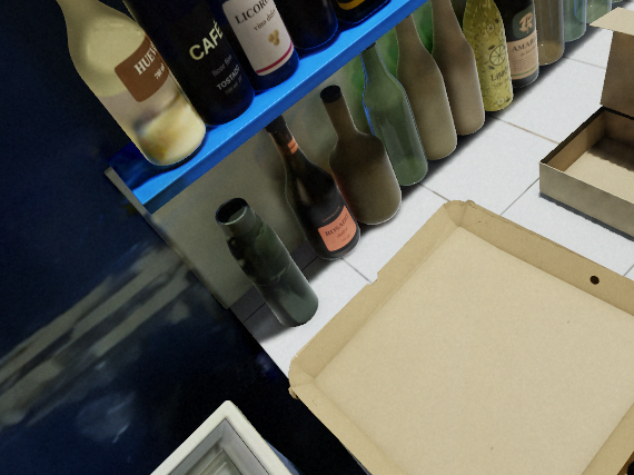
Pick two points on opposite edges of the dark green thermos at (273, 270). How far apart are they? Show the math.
Actual size ≈ 7.0 cm
Opposite edges: (254, 285), (292, 258)
Size in pixels = √((292 − 254)² + (285 − 258)²) = 47 px
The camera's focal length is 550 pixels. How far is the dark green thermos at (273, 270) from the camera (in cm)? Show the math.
Depth = focal length × actual size ÷ size in pixels = 550 × 7.0 ÷ 47 = 81.9 cm
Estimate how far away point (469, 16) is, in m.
0.923
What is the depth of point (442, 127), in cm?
95.9
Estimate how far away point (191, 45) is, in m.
0.599
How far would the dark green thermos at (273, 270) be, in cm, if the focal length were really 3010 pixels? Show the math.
Depth = focal length × actual size ÷ size in pixels = 3010 × 7.0 ÷ 47 = 448.3 cm
